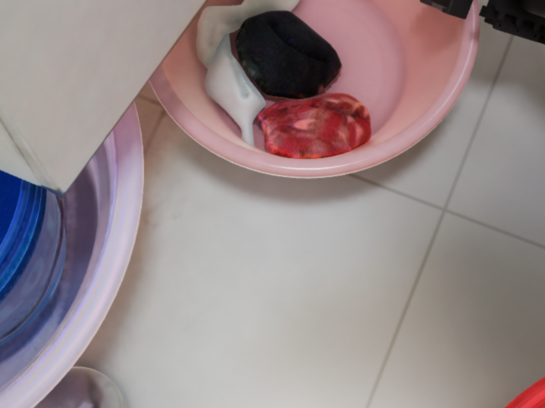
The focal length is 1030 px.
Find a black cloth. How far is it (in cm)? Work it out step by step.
Pixel: (264, 38)
Endpoints: (247, 18), (320, 92)
Apparent size = sqrt((320 - 247)**2 + (92 - 18)**2) = 104 px
True size ~ 10.9 cm
Depth = focal length * true size / apparent size = 1030 * 10.9 / 104 = 108.0 cm
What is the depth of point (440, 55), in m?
0.974
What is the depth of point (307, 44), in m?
1.015
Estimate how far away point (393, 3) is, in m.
1.050
